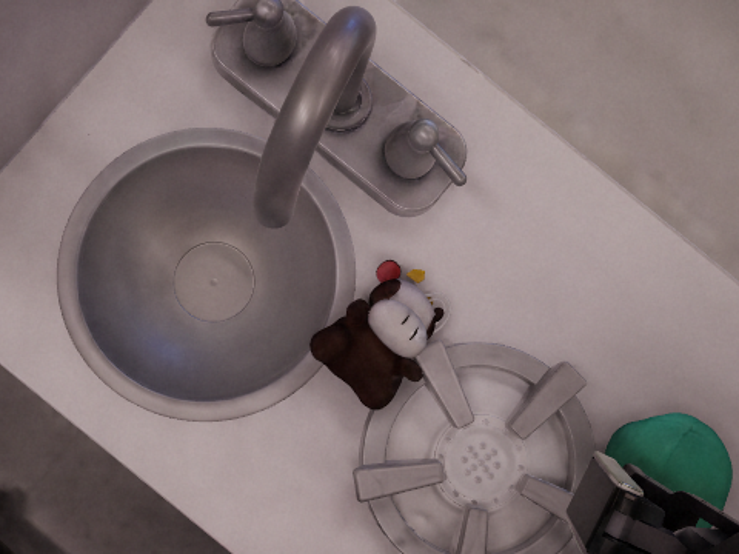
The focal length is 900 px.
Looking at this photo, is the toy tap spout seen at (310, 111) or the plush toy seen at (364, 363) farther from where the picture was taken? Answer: The plush toy.
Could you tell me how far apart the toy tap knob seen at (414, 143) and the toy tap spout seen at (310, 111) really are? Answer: Roughly 11.4 cm.
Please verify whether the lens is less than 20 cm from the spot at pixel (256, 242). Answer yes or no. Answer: No.
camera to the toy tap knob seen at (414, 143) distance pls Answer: Roughly 45.4 cm.
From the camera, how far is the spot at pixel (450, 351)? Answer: Roughly 50.1 cm.
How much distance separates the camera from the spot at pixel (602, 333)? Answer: Roughly 52.3 cm.
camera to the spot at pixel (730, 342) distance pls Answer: Roughly 53.1 cm.
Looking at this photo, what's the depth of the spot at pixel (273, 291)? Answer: Roughly 56.0 cm.
